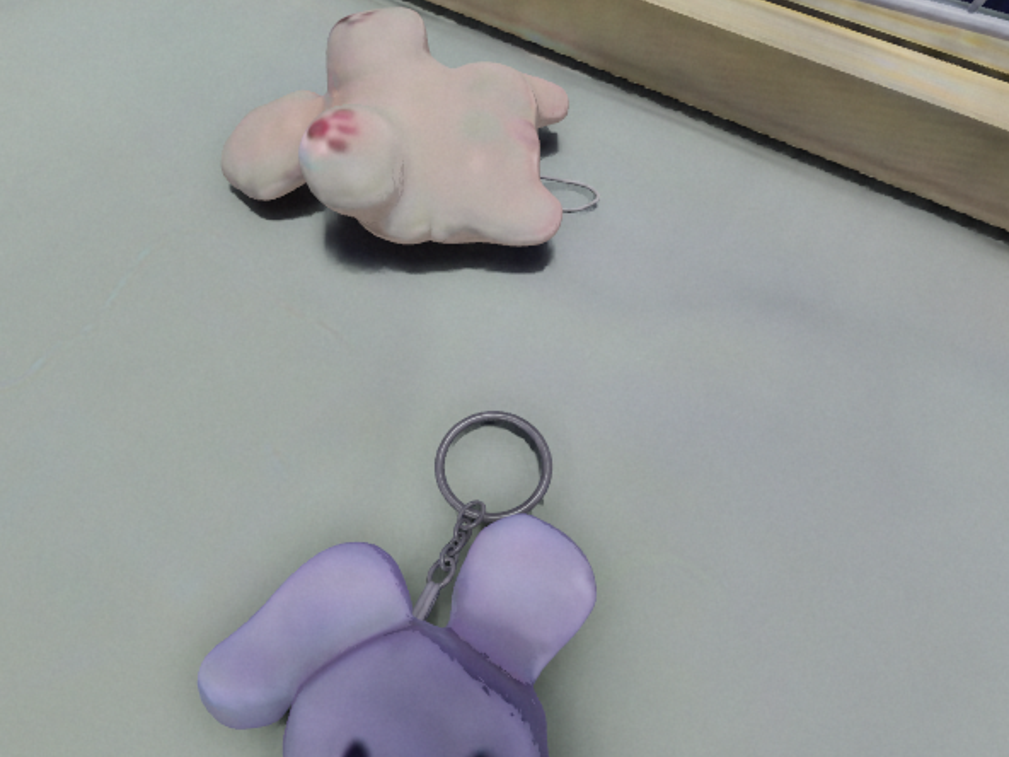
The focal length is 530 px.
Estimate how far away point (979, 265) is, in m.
0.169
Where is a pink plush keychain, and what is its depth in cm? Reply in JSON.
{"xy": [450, 125], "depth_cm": 14.8}
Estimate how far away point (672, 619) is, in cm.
12.3
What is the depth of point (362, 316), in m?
0.158
